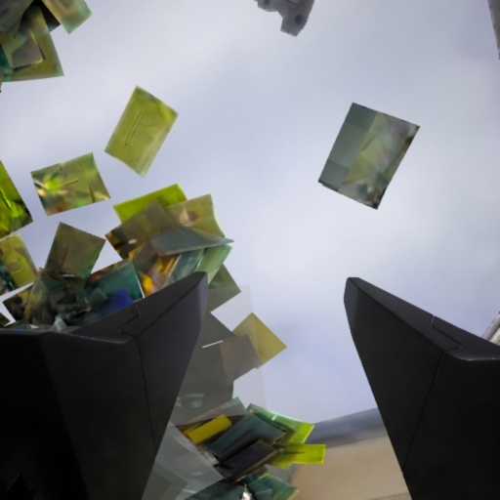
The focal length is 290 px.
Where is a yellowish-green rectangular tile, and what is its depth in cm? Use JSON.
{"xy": [152, 119], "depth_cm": 16.3}
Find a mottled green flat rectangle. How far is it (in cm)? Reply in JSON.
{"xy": [58, 179], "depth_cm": 17.5}
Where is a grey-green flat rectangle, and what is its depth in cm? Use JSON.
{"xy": [368, 136], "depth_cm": 15.4}
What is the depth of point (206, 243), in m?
0.169
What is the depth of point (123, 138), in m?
0.167
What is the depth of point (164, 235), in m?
0.171
